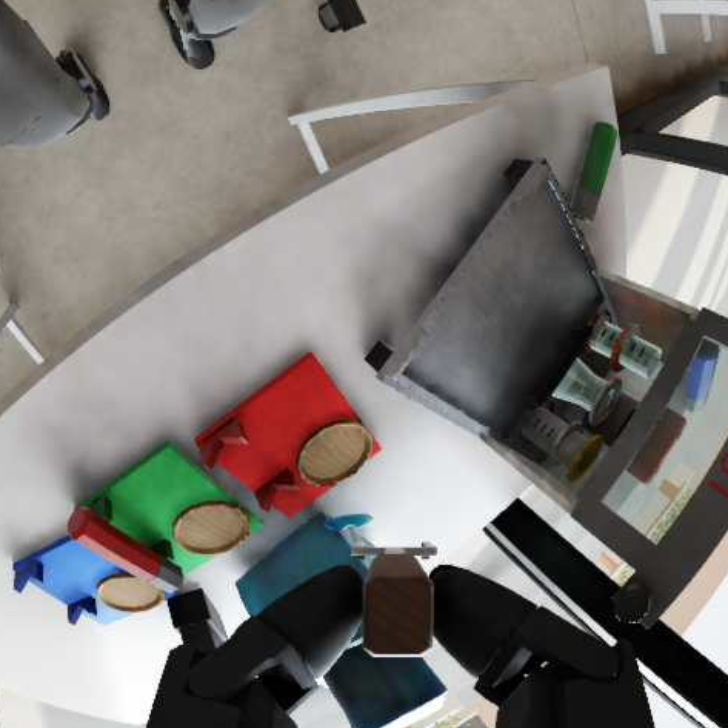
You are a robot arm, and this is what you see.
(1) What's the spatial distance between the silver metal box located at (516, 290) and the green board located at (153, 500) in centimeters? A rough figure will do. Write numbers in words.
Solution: twenty-four centimetres
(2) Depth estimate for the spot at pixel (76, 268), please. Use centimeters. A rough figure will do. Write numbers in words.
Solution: seventy centimetres
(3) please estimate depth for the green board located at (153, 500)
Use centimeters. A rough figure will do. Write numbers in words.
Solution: twenty centimetres
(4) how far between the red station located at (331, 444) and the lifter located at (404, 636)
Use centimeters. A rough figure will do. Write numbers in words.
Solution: sixteen centimetres
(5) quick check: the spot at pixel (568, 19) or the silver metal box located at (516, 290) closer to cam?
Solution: the silver metal box located at (516, 290)
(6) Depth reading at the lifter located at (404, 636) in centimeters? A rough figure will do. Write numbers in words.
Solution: eight centimetres
